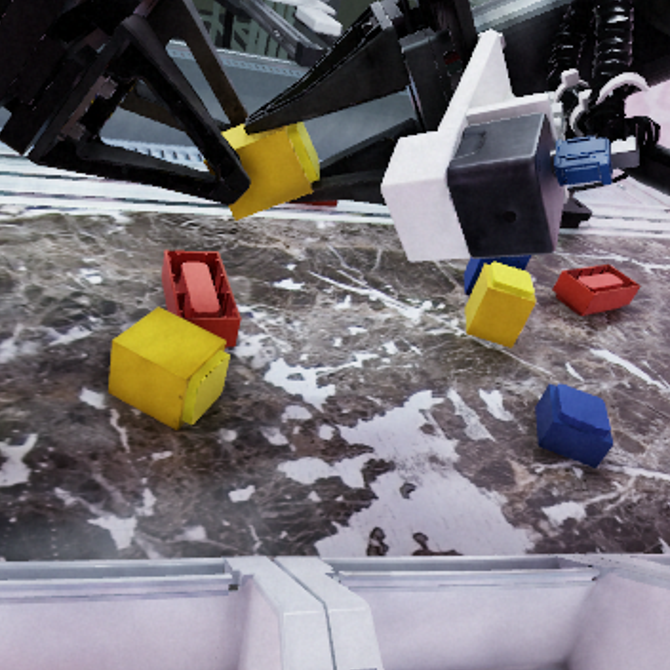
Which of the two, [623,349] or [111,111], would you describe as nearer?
[111,111]

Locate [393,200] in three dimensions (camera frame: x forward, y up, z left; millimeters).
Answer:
(165, 41, -17)

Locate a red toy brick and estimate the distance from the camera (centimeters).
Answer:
[613,286], 45.3 centimeters

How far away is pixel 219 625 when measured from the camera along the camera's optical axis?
17.8 cm

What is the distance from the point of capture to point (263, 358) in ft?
1.029

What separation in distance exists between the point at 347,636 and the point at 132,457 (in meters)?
0.144

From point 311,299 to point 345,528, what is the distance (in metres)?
0.158

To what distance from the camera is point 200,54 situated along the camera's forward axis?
251 mm

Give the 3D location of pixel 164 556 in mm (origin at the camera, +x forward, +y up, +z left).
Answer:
(220, -77, 61)

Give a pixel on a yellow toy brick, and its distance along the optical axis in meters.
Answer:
(166, 370), 0.246 meters

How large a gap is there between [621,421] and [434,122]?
0.233 metres

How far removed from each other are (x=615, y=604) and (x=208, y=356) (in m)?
0.177

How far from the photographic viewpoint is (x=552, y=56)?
7.76 inches

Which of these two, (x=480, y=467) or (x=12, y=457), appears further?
(x=480, y=467)

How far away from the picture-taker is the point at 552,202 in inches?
6.23

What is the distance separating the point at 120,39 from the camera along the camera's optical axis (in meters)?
0.177

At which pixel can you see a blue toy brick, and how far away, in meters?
(562, 425), 0.305 meters

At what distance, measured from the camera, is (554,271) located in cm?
49.5

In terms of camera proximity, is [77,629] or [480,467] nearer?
[77,629]

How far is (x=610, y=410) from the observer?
1.176ft
